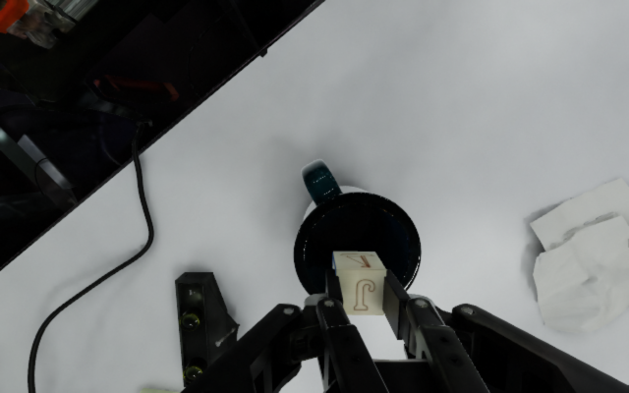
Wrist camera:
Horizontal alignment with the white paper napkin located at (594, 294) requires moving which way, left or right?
right
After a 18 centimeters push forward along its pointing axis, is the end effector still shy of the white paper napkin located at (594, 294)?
No
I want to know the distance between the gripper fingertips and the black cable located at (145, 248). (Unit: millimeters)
255
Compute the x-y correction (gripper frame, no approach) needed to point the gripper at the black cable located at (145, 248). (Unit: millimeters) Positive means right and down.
-217, 24
